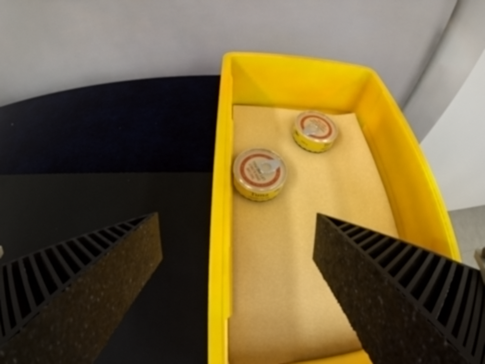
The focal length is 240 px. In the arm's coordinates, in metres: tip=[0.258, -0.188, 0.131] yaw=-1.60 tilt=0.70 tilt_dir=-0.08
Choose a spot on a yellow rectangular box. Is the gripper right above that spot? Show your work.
Yellow rectangular box: pixel (412, 215)
Where the gripper would land: (234, 275)
Error right in the picture ≈ 0.241 m
Error up in the picture ≈ 0.052 m
Picture right, in the arm's axes = (cos(yaw), sin(yaw)) = (cos(-1.60), sin(-1.60)) = (-0.029, -1.000)
Picture up, in the arm's axes = (-sin(yaw), cos(yaw)) = (1.000, -0.029)
Move = error right * picture right + error up * picture up = 0.241 * (-0.029, -1.000) + 0.052 * (1.000, -0.029) = (0.045, -0.243) m
New position = tip + move = (0.258, -0.188) + (0.045, -0.243) = (0.303, -0.431) m
Length of the move = sqrt(0.045^2 + (-0.243)^2) = 0.247 m
Lined up (within 0.02 m)? 0.247 >= 0.02, so no
